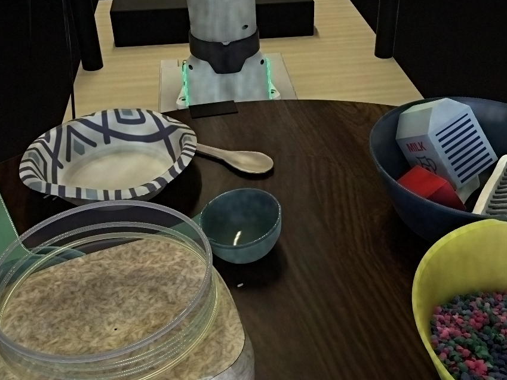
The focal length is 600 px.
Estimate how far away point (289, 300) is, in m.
0.42
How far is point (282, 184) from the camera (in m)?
0.54
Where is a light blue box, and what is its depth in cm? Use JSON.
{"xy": [455, 146], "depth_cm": 49.0}
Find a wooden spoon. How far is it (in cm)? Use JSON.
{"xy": [242, 158], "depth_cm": 57.1}
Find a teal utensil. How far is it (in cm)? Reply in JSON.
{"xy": [230, 225], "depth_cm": 47.9}
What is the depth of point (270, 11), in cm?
143.0
